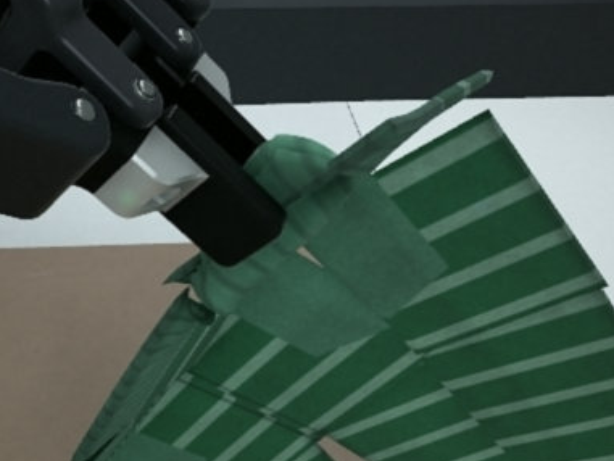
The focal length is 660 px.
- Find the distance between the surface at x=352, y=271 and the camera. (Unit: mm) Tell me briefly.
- Estimated at 258 millimetres.
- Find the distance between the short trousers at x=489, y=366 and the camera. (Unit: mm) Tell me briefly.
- Its depth is about 295 millimetres.
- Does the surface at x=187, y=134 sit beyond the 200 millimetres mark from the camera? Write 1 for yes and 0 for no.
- 0
